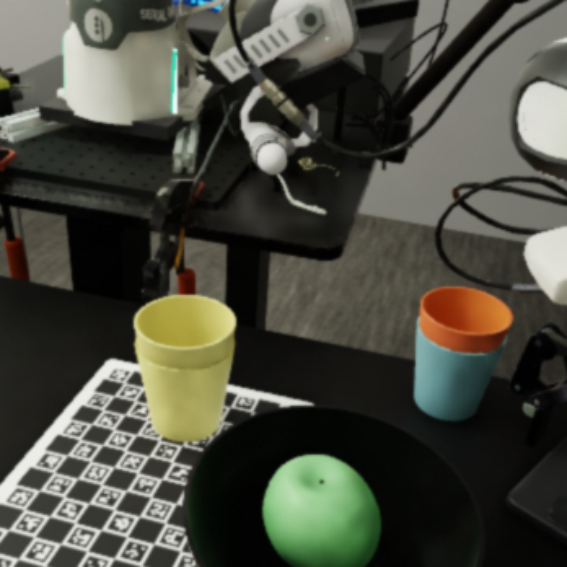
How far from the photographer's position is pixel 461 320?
675mm

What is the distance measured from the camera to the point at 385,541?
0.508 m

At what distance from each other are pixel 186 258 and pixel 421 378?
1878mm

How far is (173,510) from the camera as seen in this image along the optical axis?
1.772ft

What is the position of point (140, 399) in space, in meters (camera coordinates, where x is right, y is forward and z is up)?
(-0.124, 0.649, -0.102)

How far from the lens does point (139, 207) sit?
826 millimetres

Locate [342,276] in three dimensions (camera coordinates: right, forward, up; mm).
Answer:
(193, 2430, 21)

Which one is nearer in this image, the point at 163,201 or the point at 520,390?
the point at 520,390

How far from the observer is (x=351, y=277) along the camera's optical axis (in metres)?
2.423

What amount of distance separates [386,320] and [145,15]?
4.823ft

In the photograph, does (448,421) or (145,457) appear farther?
(448,421)

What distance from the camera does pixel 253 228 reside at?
2.621 feet

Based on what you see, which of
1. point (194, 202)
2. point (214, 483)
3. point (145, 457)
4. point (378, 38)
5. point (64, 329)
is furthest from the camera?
point (378, 38)

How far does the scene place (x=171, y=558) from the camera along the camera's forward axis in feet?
1.649

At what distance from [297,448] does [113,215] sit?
396 millimetres

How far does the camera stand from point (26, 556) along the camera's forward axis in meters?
0.497

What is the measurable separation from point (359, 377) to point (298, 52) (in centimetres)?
38.4
